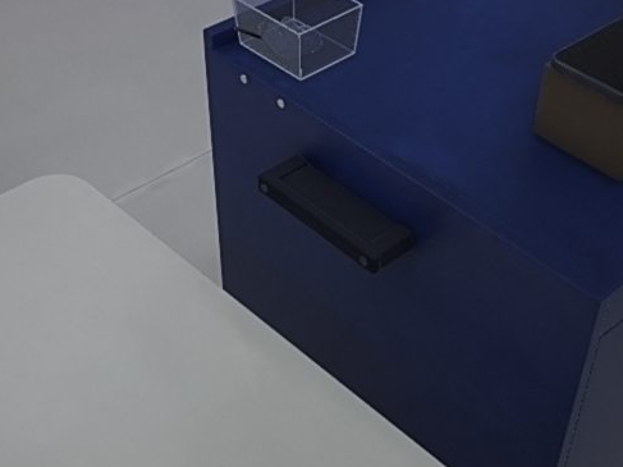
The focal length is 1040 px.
Compared with the brown cardboard box seen at (x=591, y=123), is the clear plastic box seen at (x=323, y=3) farther from the camera?
A: No B: Yes
B
Check whether the distance from the camera to the point at (x=335, y=365) exceeds 2000 millimeters.
A: Yes B: No
B
Looking at this photo, what's the depth of the point at (x=411, y=362)?
A: 1558 millimeters B: 879 millimeters C: 2761 millimeters
B
Next, the distance between the brown cardboard box seen at (x=591, y=123) and the clear plastic box seen at (x=323, y=3).
A: 265 millimeters B: 144 millimeters
A
How far off is the point at (x=8, y=381) from whoever took this picture?
A: 511 millimeters B: 811 millimeters
B
Which is nearer to us in this shot, the point at (x=252, y=294) or the point at (x=233, y=51)?
A: the point at (x=233, y=51) B: the point at (x=252, y=294)
A
Compute the norm of the vector from the point at (x=499, y=165) to the point at (x=411, y=362).
A: 109 millimeters B: 196 millimeters C: 60 millimeters
B
Tell me how far into the scene the point at (x=106, y=115) sits, measured from the camera.
A: 2309 millimeters B: 6041 millimeters C: 3735 millimeters
A
